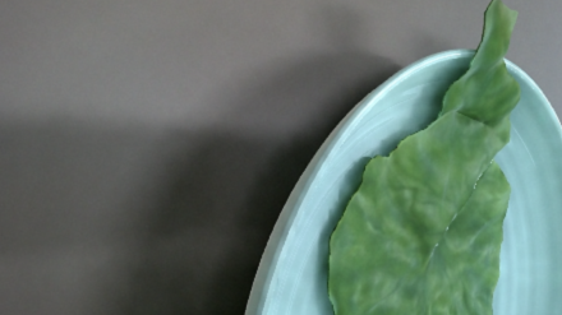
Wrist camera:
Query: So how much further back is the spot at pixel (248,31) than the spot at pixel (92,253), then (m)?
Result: 0.030 metres
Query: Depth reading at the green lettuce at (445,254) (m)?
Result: 0.233 metres
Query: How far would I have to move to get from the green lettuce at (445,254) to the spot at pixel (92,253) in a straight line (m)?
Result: 0.136 metres
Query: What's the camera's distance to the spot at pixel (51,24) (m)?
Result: 0.141 metres
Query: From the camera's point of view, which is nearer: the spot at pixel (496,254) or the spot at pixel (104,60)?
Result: The spot at pixel (104,60)
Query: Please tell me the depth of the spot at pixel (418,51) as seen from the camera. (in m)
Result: 0.237 metres
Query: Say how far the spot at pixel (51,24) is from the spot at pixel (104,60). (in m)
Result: 0.014 metres
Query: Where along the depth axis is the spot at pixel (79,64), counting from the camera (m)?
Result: 0.146 metres
